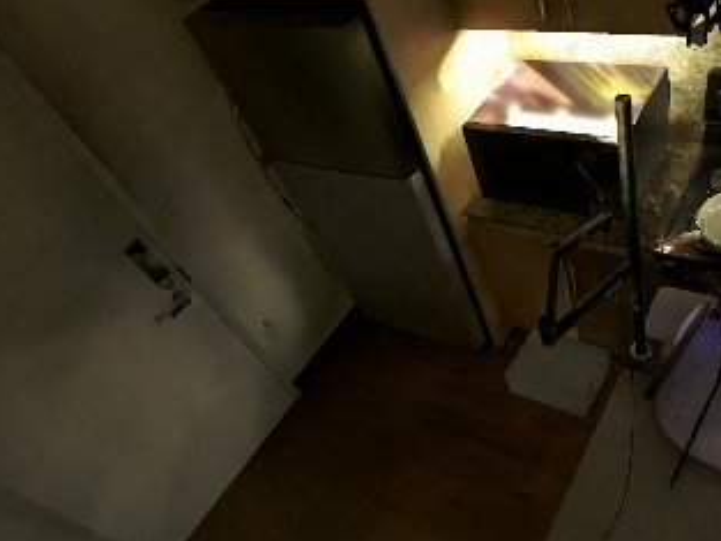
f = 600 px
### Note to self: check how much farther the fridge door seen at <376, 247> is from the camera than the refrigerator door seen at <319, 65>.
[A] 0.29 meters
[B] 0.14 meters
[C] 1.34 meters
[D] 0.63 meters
D

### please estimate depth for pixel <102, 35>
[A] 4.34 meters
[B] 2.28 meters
B

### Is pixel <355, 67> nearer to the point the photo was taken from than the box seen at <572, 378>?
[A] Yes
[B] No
A

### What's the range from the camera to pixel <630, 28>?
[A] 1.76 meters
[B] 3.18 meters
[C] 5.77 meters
A

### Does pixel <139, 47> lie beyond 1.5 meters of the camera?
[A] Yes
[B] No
A

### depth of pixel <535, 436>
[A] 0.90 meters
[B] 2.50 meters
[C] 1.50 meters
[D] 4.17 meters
B

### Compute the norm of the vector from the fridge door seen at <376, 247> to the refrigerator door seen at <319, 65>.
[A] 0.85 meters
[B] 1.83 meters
A

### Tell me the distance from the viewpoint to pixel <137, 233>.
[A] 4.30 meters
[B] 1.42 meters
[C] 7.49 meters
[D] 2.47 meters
D

